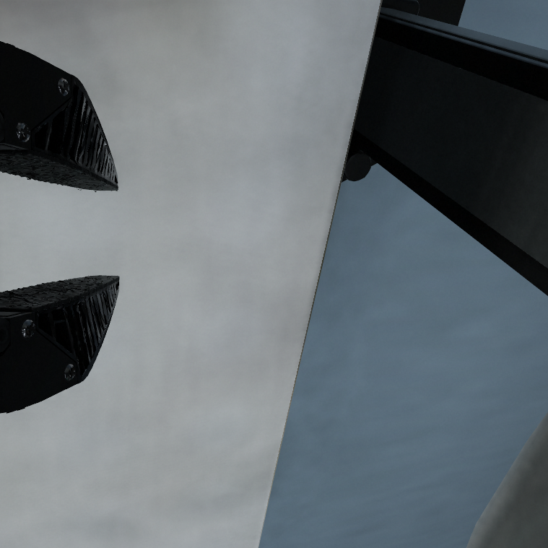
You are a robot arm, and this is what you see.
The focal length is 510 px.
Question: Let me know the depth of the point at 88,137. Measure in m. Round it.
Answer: That's 0.16 m.

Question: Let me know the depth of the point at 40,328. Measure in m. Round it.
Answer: That's 0.14 m.

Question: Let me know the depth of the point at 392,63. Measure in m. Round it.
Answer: That's 0.54 m.

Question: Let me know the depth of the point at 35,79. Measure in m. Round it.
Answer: That's 0.13 m.

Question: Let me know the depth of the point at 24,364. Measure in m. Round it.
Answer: That's 0.13 m.

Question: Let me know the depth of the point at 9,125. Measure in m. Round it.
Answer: That's 0.12 m.

